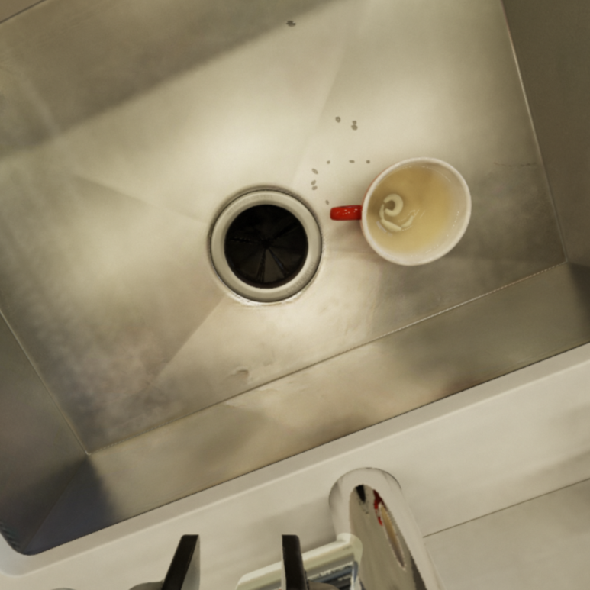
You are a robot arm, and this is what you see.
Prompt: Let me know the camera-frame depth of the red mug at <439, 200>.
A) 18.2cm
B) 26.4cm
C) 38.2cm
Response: C

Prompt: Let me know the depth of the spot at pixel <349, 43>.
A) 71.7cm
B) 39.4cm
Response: B

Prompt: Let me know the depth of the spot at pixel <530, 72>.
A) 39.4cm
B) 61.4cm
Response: A

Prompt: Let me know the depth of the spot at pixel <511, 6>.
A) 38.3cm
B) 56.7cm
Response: A

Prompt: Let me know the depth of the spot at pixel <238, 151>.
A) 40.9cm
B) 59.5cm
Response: A

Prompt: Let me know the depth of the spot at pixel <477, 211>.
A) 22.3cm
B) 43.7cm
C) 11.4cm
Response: B

